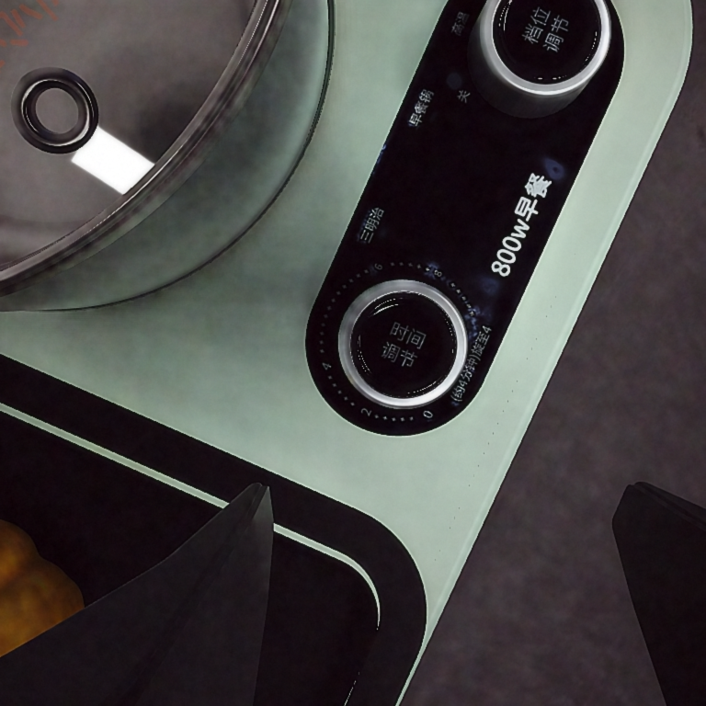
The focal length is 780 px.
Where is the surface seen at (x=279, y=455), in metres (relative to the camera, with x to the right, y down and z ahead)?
(-0.020, 0.029, 0.217)

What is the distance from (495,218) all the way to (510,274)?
0.016m

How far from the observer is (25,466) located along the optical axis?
8.95 inches

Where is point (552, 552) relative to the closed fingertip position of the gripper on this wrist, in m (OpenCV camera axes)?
(0.056, 0.047, 0.150)

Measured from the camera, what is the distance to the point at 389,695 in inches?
8.64

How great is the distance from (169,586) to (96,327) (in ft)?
0.503

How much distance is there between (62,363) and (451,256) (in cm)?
11.2

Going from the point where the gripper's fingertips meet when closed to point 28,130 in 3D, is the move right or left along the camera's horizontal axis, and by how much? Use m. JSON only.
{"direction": "left", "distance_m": 0.063}

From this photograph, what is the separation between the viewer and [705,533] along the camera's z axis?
9.4cm

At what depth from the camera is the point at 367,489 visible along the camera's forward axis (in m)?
0.217

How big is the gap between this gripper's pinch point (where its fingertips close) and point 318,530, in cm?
10.0

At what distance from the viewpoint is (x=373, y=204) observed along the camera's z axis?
21.3cm

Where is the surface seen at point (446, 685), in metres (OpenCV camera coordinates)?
(0.033, 0.119, 0.277)

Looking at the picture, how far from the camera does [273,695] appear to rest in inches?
9.04

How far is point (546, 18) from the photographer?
0.191 metres

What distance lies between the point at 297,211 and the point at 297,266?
15 mm

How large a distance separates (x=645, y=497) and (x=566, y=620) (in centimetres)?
18.1

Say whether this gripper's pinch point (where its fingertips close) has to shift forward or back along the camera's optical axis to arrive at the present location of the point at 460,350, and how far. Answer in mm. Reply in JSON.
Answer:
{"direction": "forward", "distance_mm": 70}

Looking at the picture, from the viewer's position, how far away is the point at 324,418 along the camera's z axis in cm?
21.6

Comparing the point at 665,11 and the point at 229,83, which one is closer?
the point at 229,83

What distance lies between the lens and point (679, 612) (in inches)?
4.03

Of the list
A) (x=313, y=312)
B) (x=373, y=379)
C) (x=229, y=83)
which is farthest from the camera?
(x=313, y=312)

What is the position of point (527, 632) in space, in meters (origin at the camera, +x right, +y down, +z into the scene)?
(0.062, 0.099, 0.276)

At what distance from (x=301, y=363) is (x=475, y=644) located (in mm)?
131

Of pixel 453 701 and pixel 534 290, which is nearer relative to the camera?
pixel 534 290

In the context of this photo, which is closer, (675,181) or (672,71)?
(672,71)

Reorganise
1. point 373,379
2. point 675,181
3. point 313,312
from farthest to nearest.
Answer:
point 675,181 → point 313,312 → point 373,379
